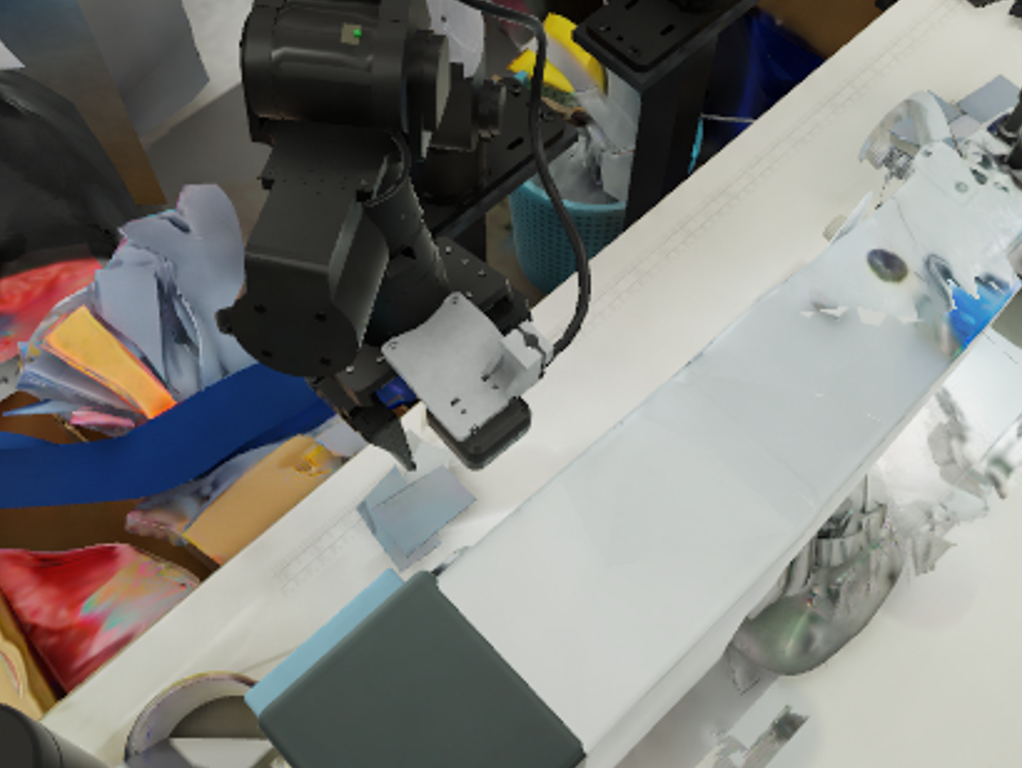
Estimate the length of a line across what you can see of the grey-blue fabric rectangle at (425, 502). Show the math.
Real span: about 5.7 cm
Endpoints: (389, 533), (455, 478)
Apparent span = sqrt((455 - 389)^2 + (533 - 478)^2) = 86 px
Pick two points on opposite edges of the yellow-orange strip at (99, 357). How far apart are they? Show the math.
Real span: about 9.1 cm
Endpoints: (63, 321), (156, 414)
Apparent span = sqrt((156 - 63)^2 + (414 - 321)^2) = 132 px
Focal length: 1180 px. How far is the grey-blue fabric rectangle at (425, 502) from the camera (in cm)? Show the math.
Distance from the camera = focal length * real span / apparent span = 1180 * 5.7 / 86 = 78.2 cm
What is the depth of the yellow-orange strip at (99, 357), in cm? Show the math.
Distance from the camera = focal length * real span / apparent span = 1180 * 9.1 / 132 = 81.3 cm
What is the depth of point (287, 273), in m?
0.481
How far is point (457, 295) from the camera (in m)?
0.613
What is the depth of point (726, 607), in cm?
52.7
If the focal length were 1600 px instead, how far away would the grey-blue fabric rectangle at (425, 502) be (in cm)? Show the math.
Distance from the camera = focal length * real span / apparent span = 1600 * 5.7 / 86 = 106.0 cm
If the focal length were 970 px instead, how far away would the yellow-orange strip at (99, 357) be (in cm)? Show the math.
Distance from the camera = focal length * real span / apparent span = 970 * 9.1 / 132 = 66.9 cm
